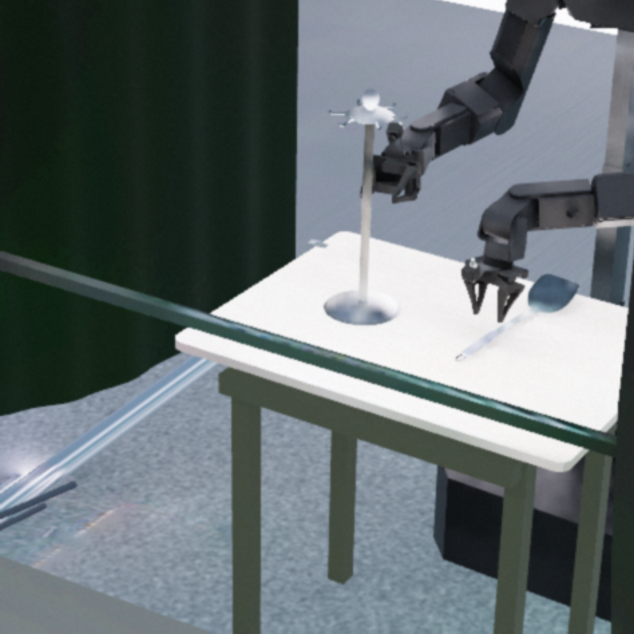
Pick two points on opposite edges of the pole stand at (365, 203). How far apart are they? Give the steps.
True span ~ 45.2 cm
Opposite edges: (362, 326), (369, 88)
Apparent span = sqrt((369 - 362)**2 + (326 - 88)**2) = 238 px
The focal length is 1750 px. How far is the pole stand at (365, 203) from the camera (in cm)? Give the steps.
Depth = focal length * true span / apparent span = 1750 * 45.2 / 238 = 332.4 cm
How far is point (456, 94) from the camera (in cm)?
357.5
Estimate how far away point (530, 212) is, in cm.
315.3
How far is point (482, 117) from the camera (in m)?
3.57
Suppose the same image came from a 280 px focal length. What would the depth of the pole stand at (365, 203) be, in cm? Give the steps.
Depth = focal length * true span / apparent span = 280 * 45.2 / 238 = 53.2 cm
